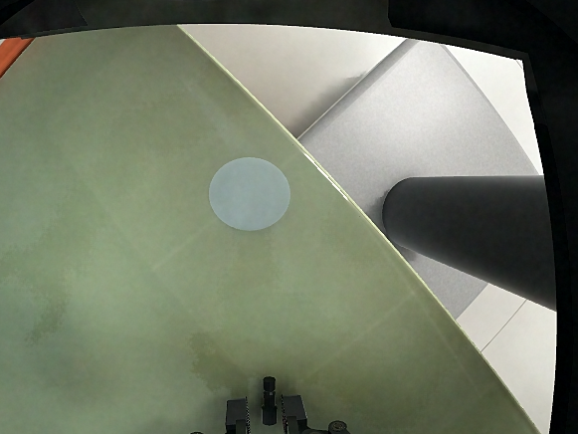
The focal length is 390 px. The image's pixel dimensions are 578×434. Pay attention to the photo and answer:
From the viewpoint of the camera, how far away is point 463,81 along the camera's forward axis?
2.209ft

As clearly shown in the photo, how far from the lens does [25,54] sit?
14.1 centimetres

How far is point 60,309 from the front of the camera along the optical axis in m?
0.154

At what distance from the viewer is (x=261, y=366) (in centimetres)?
16.7

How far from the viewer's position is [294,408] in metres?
0.148

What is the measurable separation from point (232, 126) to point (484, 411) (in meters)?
0.205

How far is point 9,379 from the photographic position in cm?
15.3

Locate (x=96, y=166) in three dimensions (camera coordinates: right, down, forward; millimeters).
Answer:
(-82, -21, 150)

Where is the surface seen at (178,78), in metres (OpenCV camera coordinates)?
(-0.046, -0.059, 0.151)

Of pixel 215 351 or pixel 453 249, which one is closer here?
pixel 215 351

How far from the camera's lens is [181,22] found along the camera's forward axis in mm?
16

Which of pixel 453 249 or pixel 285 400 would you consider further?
pixel 453 249

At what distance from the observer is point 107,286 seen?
0.510 feet

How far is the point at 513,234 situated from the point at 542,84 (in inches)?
14.13

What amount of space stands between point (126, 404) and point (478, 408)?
0.617 feet

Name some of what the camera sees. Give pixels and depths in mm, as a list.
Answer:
- black bit holder (270, 411): 161 mm

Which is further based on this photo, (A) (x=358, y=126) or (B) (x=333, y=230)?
(A) (x=358, y=126)

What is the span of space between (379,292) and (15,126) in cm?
18.4
